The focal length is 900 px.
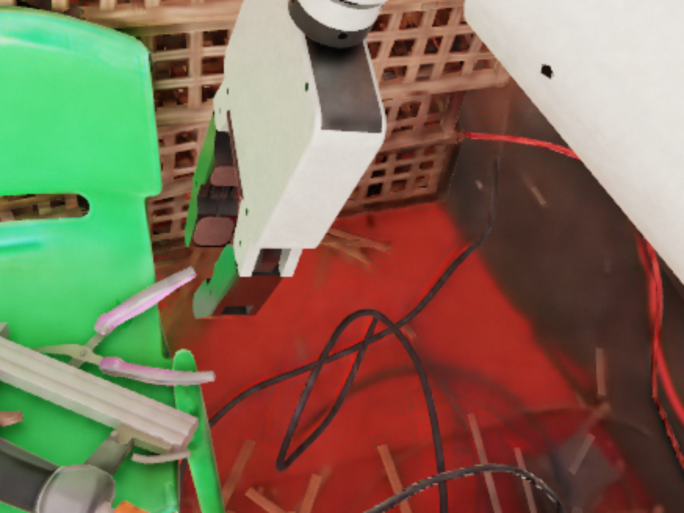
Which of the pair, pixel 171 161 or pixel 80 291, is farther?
pixel 171 161

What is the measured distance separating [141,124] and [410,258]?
22.28 inches

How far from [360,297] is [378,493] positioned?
25.8 cm

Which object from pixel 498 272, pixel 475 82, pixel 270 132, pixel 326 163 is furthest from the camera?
pixel 498 272

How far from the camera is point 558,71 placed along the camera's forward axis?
281 millimetres

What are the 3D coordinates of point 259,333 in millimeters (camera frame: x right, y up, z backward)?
(-104, -97, -1121)

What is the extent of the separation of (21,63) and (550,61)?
52.3 cm

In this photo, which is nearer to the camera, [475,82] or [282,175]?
[282,175]

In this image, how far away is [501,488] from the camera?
104.5 centimetres

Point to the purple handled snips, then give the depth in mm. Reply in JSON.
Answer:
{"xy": [157, 374], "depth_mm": 767}

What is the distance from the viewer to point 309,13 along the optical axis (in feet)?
1.517

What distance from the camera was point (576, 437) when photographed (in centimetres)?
109.2

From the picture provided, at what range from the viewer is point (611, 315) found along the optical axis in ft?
3.919

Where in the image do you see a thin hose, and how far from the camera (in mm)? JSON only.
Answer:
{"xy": [554, 499], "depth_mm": 972}

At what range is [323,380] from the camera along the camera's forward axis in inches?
43.12

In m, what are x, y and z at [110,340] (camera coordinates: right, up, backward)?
(-0.210, -0.076, -0.808)

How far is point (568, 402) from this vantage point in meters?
1.116

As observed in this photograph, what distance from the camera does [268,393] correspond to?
42.43 inches

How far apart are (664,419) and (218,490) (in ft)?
1.880
